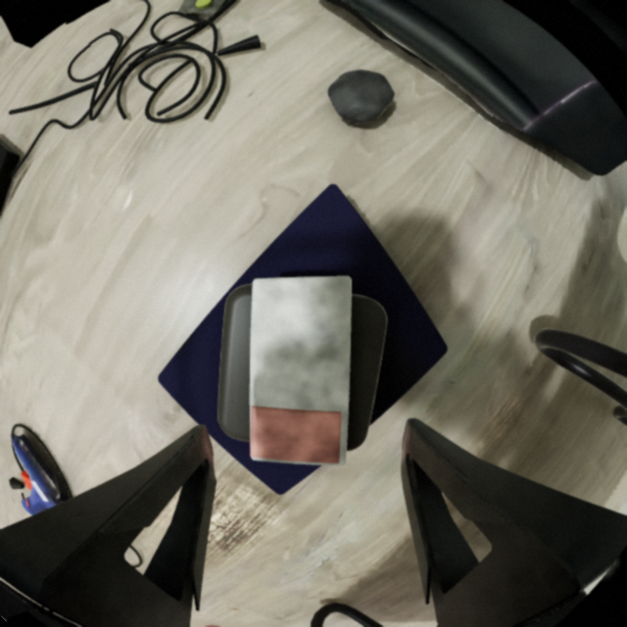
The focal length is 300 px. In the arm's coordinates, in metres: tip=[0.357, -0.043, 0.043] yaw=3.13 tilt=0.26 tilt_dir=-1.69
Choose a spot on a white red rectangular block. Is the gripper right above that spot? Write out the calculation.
White red rectangular block: pixel (281, 363)
Going straight down, the gripper lands at: (301, 393)
Gap right in the picture ≈ -0.008 m
Gap up in the picture ≈ 0.015 m
Picture right, in the arm's axes = (cos(yaw), sin(yaw)) = (cos(3.13), sin(3.13)) = (-1.000, 0.012)
Picture up, in the arm's axes = (-sin(yaw), cos(yaw)) = (-0.012, -1.000)
Move = gap right × picture right + gap up × picture up = -0.008 × (-1.000, 0.012) + 0.015 × (-0.012, -1.000) = (0.008, -0.015) m
Target = tip + move = (0.357, -0.043) + (0.008, -0.015) = (0.365, -0.058) m
Length of the move = √(0.008² + (-0.015)²) = 0.017 m
Lined up (within 0.02 m)? 0.017 < 0.02, so yes
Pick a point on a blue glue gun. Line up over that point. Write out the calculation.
Blue glue gun: pixel (46, 481)
Going straight down, the gripper lands at: (301, 393)
Gap right in the picture ≈ -0.290 m
Gap up in the picture ≈ -0.145 m
Picture right, in the arm's axes = (cos(yaw), sin(yaw)) = (cos(3.13), sin(3.13)) = (-1.000, 0.012)
Picture up, in the arm's axes = (-sin(yaw), cos(yaw)) = (-0.012, -1.000)
Move = gap right × picture right + gap up × picture up = -0.290 × (-1.000, 0.012) + (-0.145) × (-0.012, -1.000) = (0.292, 0.142) m
Target = tip + move = (0.357, -0.043) + (0.292, 0.142) = (0.649, 0.099) m
Length of the move = √(0.292² + 0.142²) = 0.325 m
Lined up already (within 0.02 m)? 0.325 ≥ 0.02, so no
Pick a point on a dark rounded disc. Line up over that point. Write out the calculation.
Dark rounded disc: pixel (364, 91)
Going straight down, the gripper lands at: (301, 393)
Gap right in the picture ≈ 0.052 m
Gap up in the picture ≈ 0.192 m
Picture right, in the arm's axes = (cos(yaw), sin(yaw)) = (cos(3.13), sin(3.13)) = (-1.000, 0.012)
Picture up, in the arm's axes = (-sin(yaw), cos(yaw)) = (-0.012, -1.000)
Move = gap right × picture right + gap up × picture up = 0.052 × (-1.000, 0.012) + 0.192 × (-0.012, -1.000) = (-0.054, -0.191) m
Target = tip + move = (0.357, -0.043) + (-0.054, -0.191) = (0.303, -0.234) m
Length of the move = √((-0.054)² + (-0.191)²) = 0.198 m
Lined up already (within 0.02 m)? 0.198 ≥ 0.02, so no
